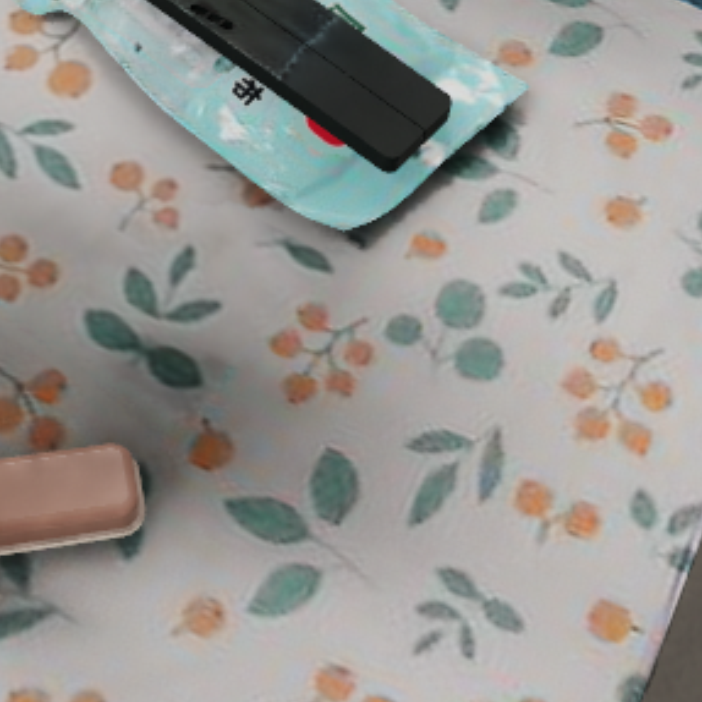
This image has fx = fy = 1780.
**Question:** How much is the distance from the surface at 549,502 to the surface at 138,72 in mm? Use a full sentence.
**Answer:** The segment joining the surface at 549,502 and the surface at 138,72 has a length of 358 millimetres.

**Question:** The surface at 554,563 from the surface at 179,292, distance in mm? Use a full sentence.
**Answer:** The distance separating the surface at 554,563 and the surface at 179,292 is roughly 263 millimetres.

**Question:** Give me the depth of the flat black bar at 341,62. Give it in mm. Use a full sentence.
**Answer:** The flat black bar at 341,62 lies at roughly 1067 millimetres from the camera.

